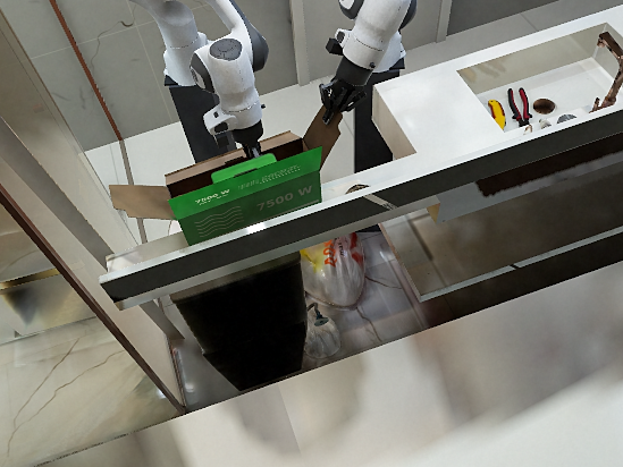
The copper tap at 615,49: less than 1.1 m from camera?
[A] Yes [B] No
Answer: B
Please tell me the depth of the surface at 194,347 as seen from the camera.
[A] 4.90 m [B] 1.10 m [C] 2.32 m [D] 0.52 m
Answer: C
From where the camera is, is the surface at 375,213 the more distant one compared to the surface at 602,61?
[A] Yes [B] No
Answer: B
